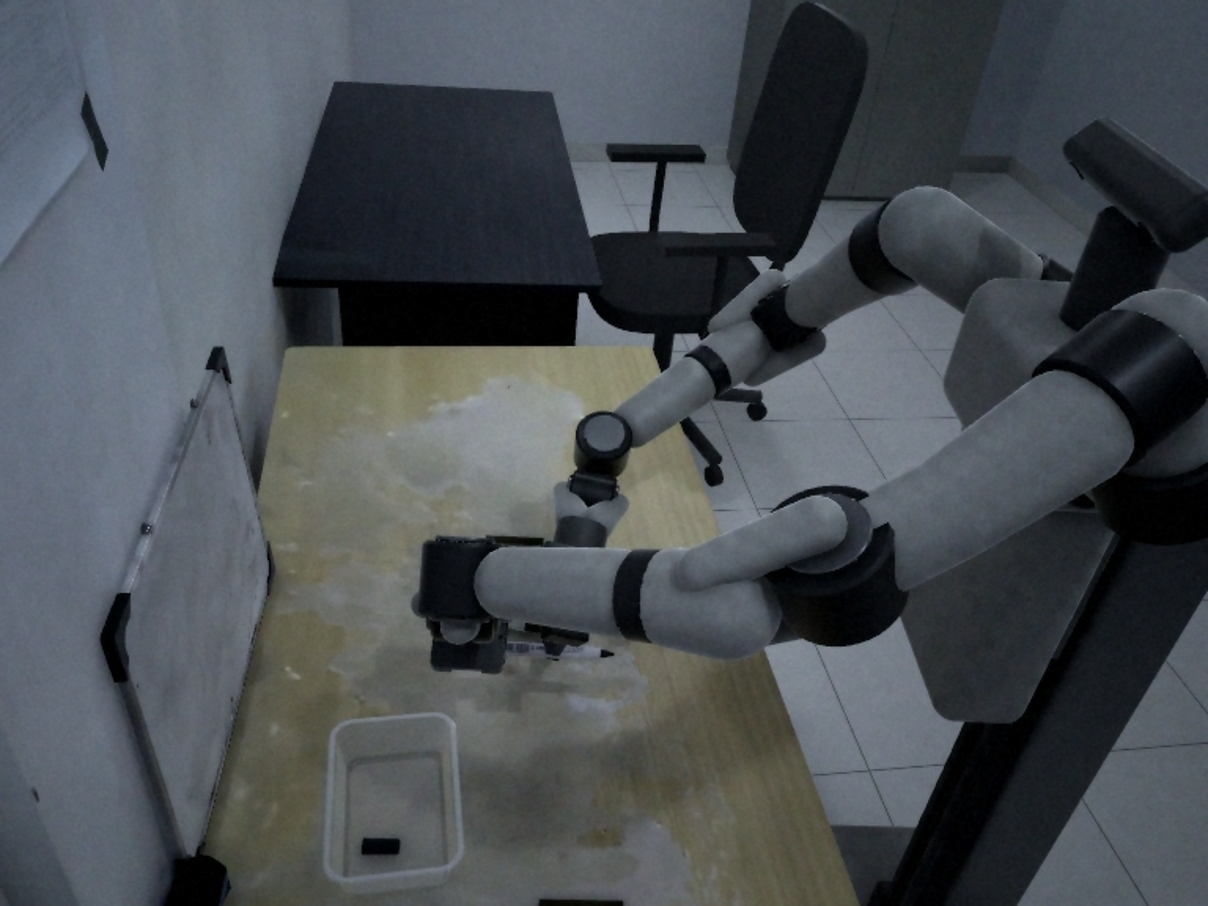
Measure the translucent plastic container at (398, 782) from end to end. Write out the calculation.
Real size ≈ 16.5 cm
Endpoints: (383, 717), (396, 891)
Apparent size = √((396 − 383)² + (891 − 717)²) = 174 px
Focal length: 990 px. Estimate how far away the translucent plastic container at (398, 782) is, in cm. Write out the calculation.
Depth = focal length × real size ÷ apparent size = 990 × 16.5 ÷ 174 = 93.9 cm
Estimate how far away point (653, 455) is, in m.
1.44
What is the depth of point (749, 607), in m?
0.62
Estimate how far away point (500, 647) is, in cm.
90.0
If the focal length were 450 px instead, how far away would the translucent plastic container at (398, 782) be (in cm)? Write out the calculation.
Depth = focal length × real size ÷ apparent size = 450 × 16.5 ÷ 174 = 42.7 cm
